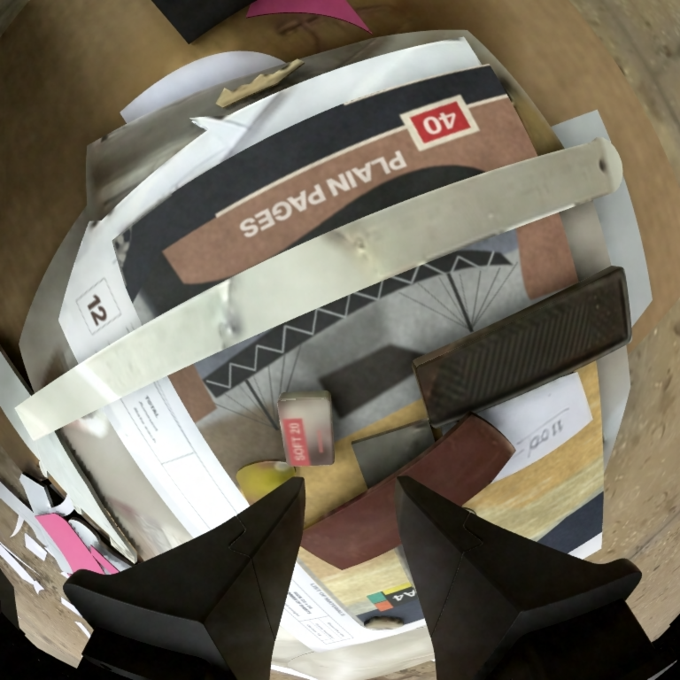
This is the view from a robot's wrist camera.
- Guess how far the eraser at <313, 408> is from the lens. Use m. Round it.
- 0.13 m.
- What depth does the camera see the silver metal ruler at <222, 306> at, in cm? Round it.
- 13 cm.
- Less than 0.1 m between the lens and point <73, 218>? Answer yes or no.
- No.
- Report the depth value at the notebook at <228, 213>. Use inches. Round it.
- 5 in.
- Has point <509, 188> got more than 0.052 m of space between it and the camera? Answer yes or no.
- Yes.
